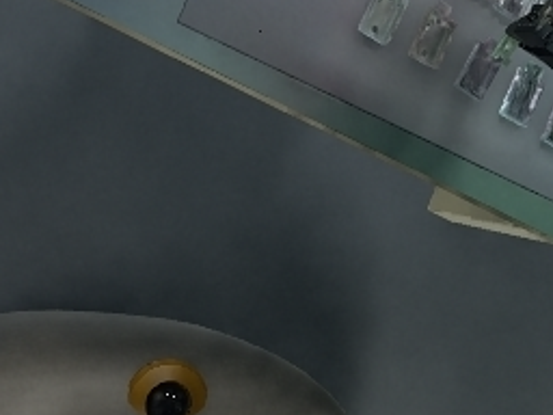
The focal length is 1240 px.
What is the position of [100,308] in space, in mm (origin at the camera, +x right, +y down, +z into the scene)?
(-192, 109, 1386)

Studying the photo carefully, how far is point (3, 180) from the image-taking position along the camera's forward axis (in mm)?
1333

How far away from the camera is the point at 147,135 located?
1.386m

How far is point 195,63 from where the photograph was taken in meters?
0.683

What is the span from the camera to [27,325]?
118.9 cm

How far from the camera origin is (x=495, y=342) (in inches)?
62.32

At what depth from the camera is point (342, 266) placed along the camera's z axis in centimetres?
149.1

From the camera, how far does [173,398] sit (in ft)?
3.694

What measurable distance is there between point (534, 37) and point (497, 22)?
0.086m

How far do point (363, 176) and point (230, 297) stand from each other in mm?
217

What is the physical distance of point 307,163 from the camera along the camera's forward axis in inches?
57.49

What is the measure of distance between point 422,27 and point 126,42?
707 mm

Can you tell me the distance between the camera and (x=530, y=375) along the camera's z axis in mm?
1608

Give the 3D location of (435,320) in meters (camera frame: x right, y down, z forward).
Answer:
(0.199, 0.142, 1.546)

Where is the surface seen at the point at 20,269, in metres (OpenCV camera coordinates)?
(-0.270, 0.065, 1.349)

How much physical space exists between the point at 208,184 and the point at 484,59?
2.366 ft
